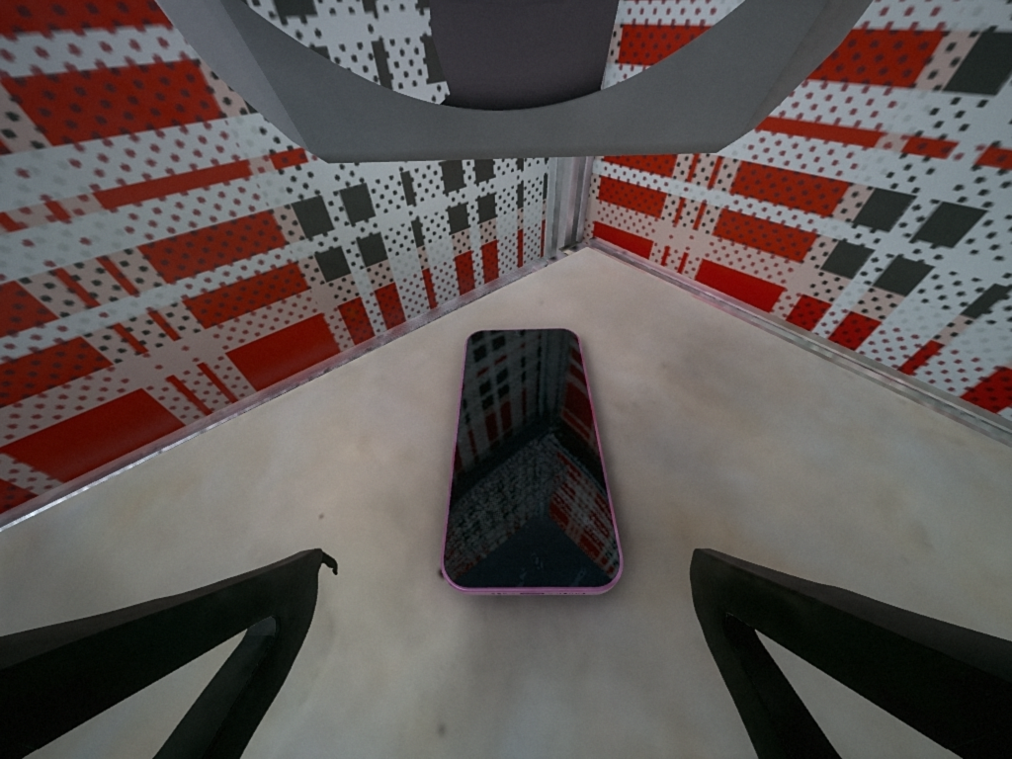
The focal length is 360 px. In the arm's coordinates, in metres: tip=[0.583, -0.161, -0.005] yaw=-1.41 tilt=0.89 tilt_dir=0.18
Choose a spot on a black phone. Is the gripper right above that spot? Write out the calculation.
Black phone: at (517, 463)
Where the gripper would land: (505, 615)
Offset right in the image ≈ 0.005 m
Offset up in the image ≈ 0.059 m
Image right, in the arm's axes = (cos(yaw), sin(yaw)) = (cos(-1.41), sin(-1.41)) = (0.160, -0.987)
Image up, in the arm's axes = (-sin(yaw), cos(yaw)) = (0.987, 0.160)
Move = offset right × image right + offset up × image up = 0.005 × (0.160, -0.987) + 0.059 × (0.987, 0.160) = (0.059, 0.005) m
New position = tip + move = (0.583, -0.161) + (0.059, 0.005) = (0.642, -0.156) m
Distance to move = √(0.059² + 0.005²) = 0.059 m
Lined up (within 0.02 m)? 0.059 ≥ 0.02, so no
